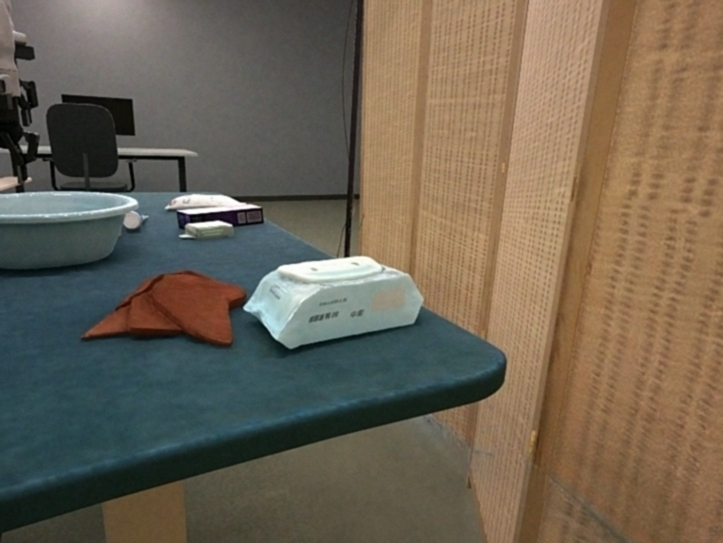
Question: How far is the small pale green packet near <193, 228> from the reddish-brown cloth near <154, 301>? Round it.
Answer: ~43 cm

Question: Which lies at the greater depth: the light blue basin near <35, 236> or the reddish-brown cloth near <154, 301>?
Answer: the light blue basin

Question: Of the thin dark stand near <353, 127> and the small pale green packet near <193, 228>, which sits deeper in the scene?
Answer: the thin dark stand

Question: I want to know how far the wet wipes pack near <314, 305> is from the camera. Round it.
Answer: ~49 cm

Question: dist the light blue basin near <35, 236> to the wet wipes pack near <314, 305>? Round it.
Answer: ~46 cm

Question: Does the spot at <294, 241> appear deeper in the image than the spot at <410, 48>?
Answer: no

